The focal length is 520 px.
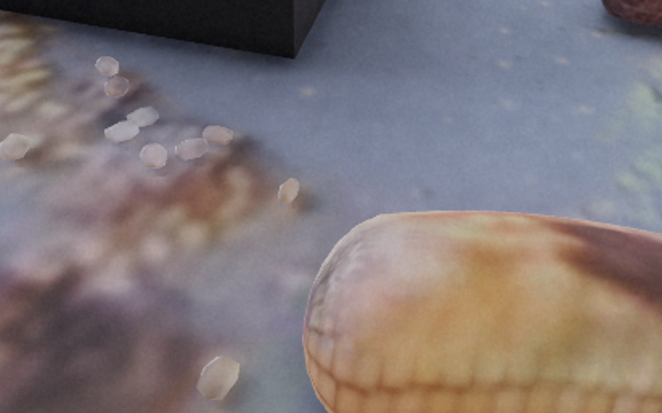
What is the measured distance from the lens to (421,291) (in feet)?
0.241

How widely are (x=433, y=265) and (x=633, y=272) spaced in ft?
0.103

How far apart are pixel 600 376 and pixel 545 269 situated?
1.7 centimetres

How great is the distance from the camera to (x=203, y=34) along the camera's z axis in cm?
19.9

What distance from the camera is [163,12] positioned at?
0.645 ft

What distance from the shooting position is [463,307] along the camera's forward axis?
71 mm

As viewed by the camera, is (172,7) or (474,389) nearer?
(474,389)

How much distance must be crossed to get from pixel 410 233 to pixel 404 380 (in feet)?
0.075

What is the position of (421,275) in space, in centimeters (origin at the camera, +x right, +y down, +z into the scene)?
(1.4, 1.0, 7.5)

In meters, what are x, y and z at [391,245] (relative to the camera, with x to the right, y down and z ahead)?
(0.010, 0.006, 0.080)

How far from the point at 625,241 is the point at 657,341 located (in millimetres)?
18

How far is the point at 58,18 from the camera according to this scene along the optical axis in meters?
0.208

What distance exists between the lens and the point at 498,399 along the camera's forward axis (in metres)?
0.070

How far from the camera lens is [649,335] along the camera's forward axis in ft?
0.228

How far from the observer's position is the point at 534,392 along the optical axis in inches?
2.73

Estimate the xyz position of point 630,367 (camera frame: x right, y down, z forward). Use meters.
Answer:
(0.043, 0.023, 0.069)

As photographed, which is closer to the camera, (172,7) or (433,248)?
(433,248)

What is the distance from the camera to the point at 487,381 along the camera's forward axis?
7.0cm

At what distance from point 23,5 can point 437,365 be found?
0.680 feet

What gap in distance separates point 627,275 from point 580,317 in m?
0.012
